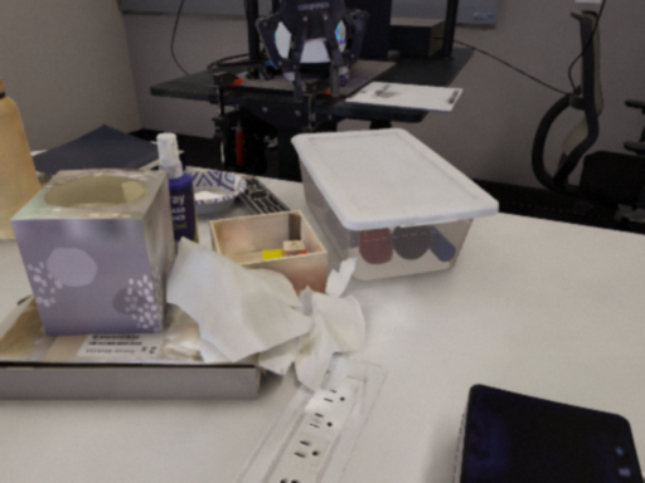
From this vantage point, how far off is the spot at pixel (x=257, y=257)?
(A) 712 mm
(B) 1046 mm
A
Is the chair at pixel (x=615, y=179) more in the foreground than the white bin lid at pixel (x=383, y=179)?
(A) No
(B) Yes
A
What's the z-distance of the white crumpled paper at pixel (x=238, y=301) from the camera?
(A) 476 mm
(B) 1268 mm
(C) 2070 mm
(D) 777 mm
A
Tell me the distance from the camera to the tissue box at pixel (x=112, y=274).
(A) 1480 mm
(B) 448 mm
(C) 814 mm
B
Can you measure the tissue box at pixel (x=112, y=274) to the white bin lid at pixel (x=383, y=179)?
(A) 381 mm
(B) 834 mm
A
